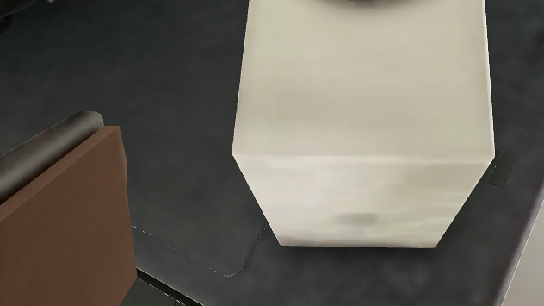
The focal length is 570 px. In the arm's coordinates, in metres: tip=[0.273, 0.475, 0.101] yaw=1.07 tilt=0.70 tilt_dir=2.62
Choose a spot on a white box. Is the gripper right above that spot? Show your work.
White box: at (383, 118)
Going straight down, the gripper lands at: (347, 280)
Gap right in the image ≈ 0.005 m
Gap up in the image ≈ 0.021 m
Image right, in the arm's axes = (cos(yaw), sin(yaw)) = (cos(1.07), sin(1.07)) = (0.480, 0.877)
Image up, in the arm's axes = (-sin(yaw), cos(yaw)) = (-0.877, 0.480)
Move = gap right × image right + gap up × image up = 0.005 × (0.480, 0.877) + 0.021 × (-0.877, 0.480) = (-0.016, 0.014) m
New position = tip + move = (0.273, 0.475) + (-0.016, 0.014) = (0.257, 0.489) m
Length of the move = √((-0.016)² + 0.014²) = 0.021 m
Lined up (within 0.02 m)? 0.021 ≥ 0.02, so no
